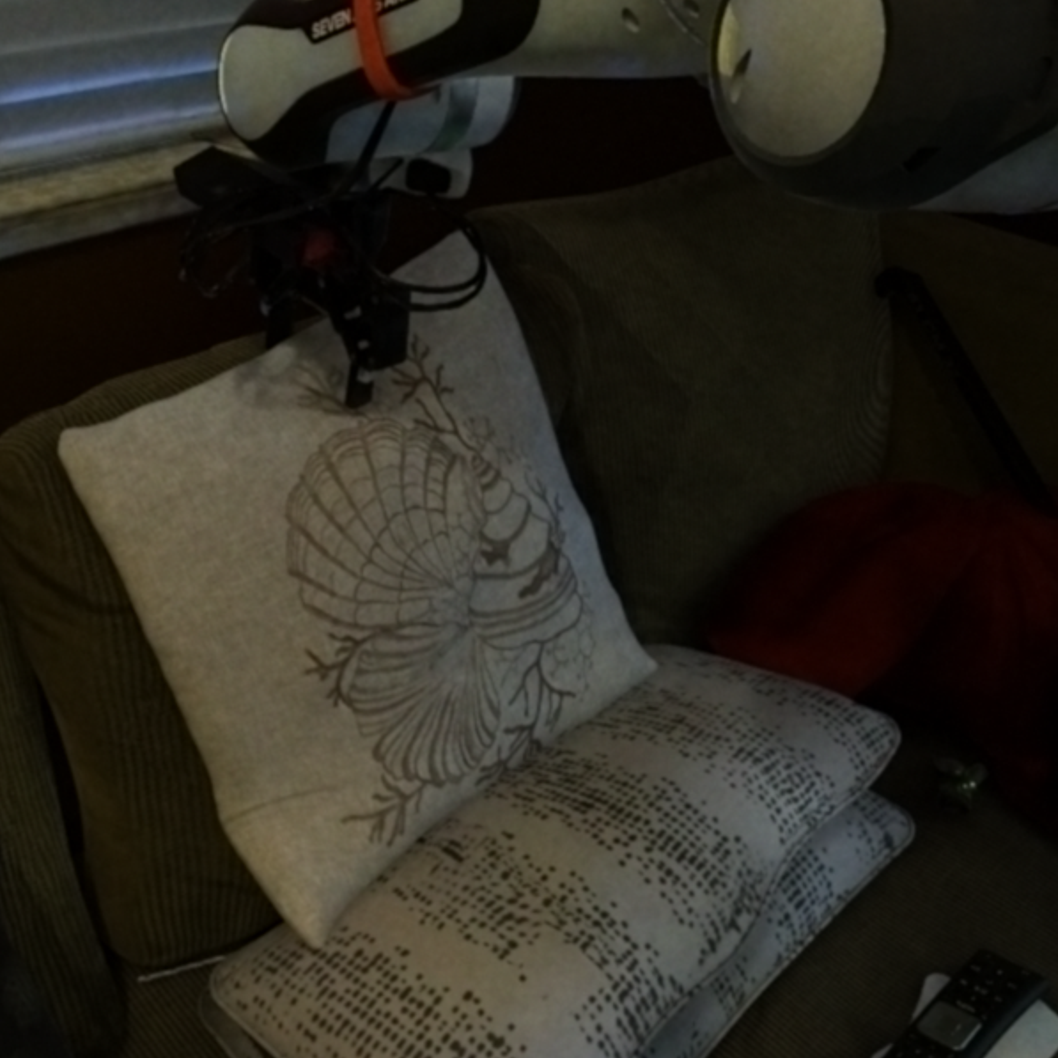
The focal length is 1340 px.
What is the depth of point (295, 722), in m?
0.937
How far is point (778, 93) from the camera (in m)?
0.418
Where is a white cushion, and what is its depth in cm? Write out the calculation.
Position in the image: (309, 582)
Edge pixels: (271, 349), (469, 798)
Apparent size = sqrt((469 - 271)^2 + (798 - 349)^2) = 491 px
Actual size: about 36.8 cm
Distance from the camera = focal length * actual size / apparent size = 1340 * 36.8 / 491 = 100.4 cm
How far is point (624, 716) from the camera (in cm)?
109.1
